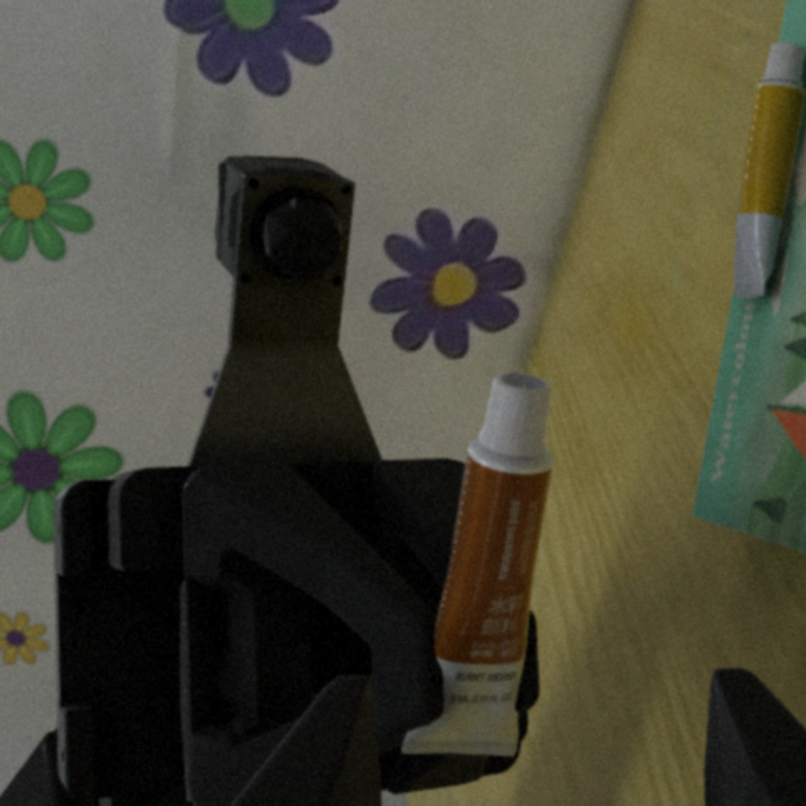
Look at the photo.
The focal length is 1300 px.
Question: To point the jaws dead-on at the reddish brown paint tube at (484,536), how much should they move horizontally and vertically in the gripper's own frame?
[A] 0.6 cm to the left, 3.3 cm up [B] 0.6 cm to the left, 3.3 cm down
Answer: B

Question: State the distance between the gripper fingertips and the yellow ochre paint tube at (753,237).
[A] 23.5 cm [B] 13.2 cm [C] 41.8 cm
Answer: A

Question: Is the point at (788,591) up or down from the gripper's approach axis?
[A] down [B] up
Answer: A

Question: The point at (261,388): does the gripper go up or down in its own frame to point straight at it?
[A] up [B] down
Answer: B

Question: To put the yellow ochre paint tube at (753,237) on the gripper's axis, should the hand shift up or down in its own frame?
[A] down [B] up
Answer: A

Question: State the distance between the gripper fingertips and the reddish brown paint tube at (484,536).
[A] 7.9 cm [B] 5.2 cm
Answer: A

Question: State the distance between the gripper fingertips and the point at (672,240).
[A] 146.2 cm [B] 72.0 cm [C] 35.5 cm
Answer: C

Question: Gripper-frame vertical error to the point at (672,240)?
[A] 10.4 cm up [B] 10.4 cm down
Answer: B

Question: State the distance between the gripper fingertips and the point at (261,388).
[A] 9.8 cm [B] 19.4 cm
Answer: B

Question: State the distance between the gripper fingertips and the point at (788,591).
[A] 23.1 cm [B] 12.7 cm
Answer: A

